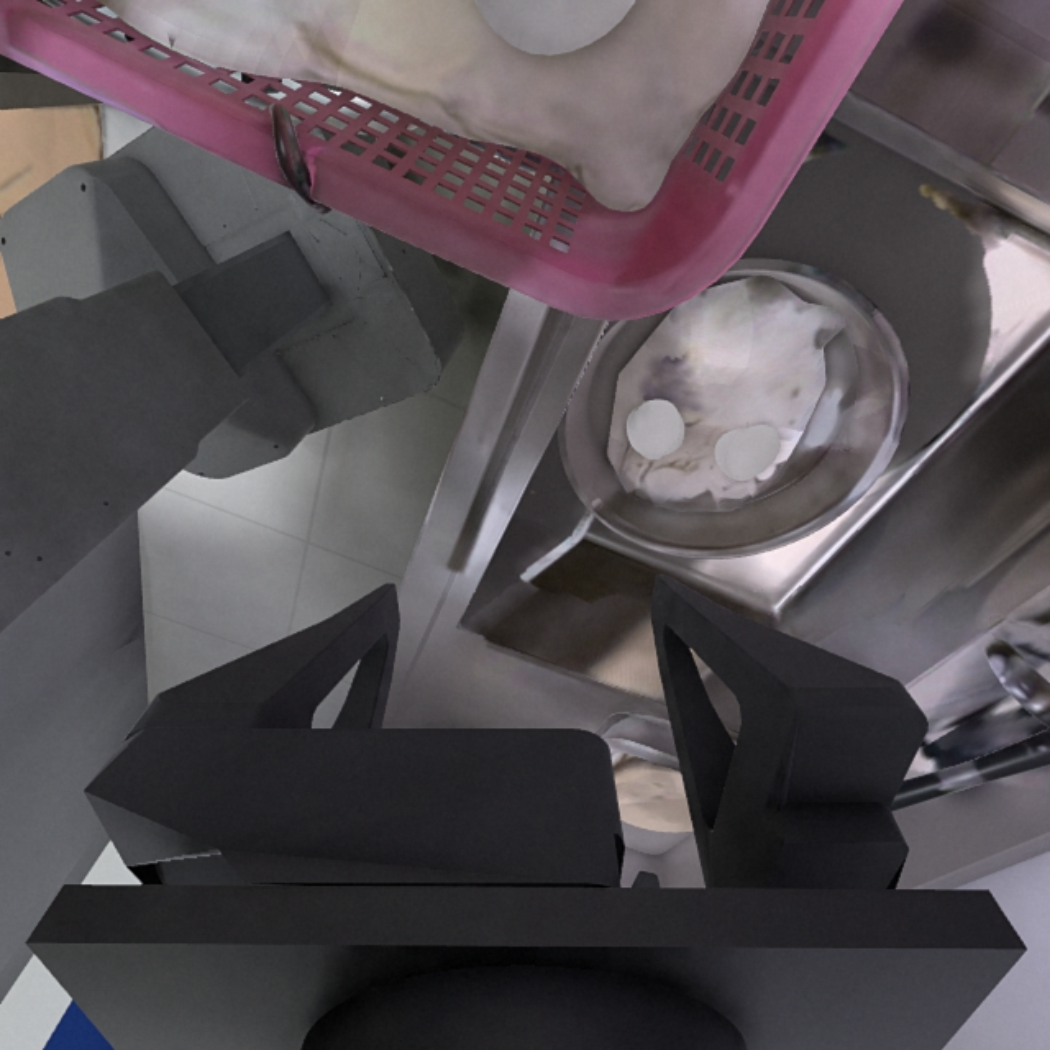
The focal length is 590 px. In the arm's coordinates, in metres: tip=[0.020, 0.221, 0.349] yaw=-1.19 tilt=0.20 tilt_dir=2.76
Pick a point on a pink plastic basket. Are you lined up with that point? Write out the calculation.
Pink plastic basket: at (837, 43)
Going straight down, the gripper lands at: (584, 294)
Gap right in the picture ≈ 0.072 m
Gap up in the picture ≈ 0.122 m
Picture right, in the arm's axes = (cos(yaw), sin(yaw)) = (cos(-1.19), sin(-1.19)) = (0.372, -0.928)
Picture up, in the arm's axes = (-sin(yaw), cos(yaw)) = (0.928, 0.372)
Move = gap right * picture right + gap up * picture up = 0.072 * (0.372, -0.928) + 0.122 * (0.928, 0.372) = (0.140, -0.021) m
Target = tip + move = (0.020, 0.221) + (0.140, -0.021) = (0.160, 0.200) m
Distance to move = sqrt(0.140^2 + (-0.021)^2) = 0.142 m
Lined up (within 0.02 m)? 0.142 >= 0.02, so no
